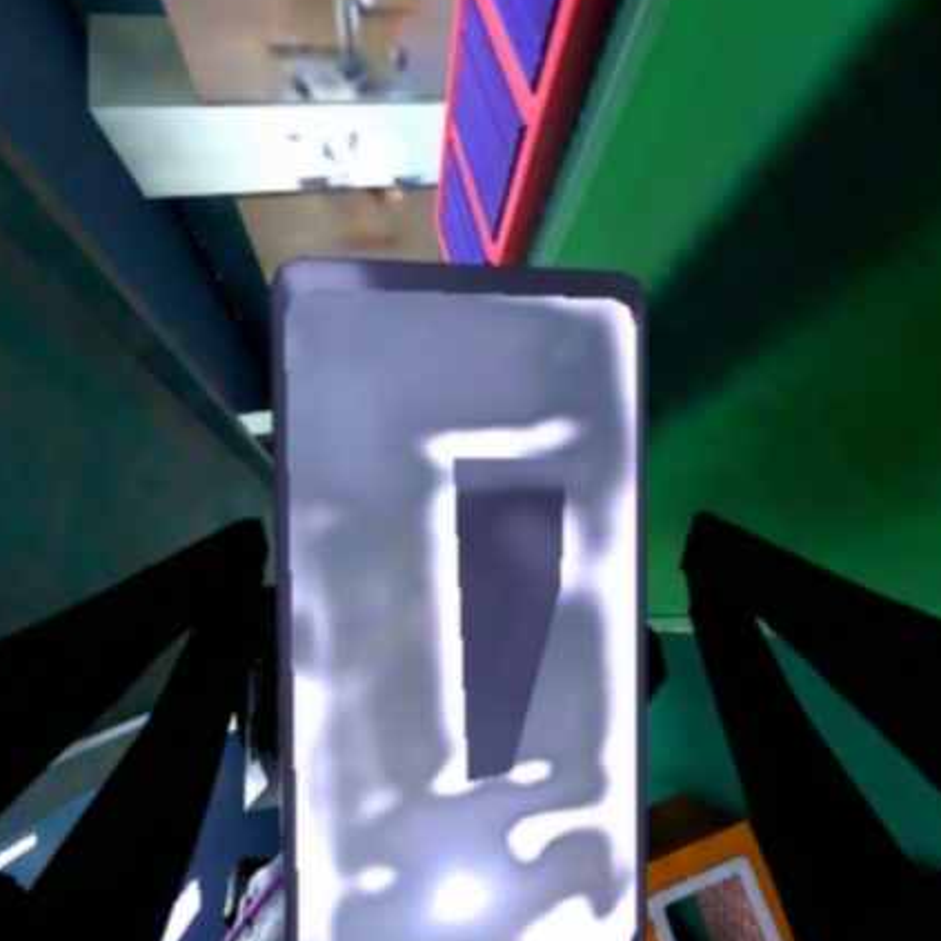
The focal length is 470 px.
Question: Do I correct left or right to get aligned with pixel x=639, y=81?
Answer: right

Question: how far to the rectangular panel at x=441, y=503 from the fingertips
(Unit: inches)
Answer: ~0.4 inches

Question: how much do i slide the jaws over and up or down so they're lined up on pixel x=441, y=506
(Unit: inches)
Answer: 0.3 inches left / 0.1 inches up

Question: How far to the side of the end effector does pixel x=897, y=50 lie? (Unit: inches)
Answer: 6.7 inches right

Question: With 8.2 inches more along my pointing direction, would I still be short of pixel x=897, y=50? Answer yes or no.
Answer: no

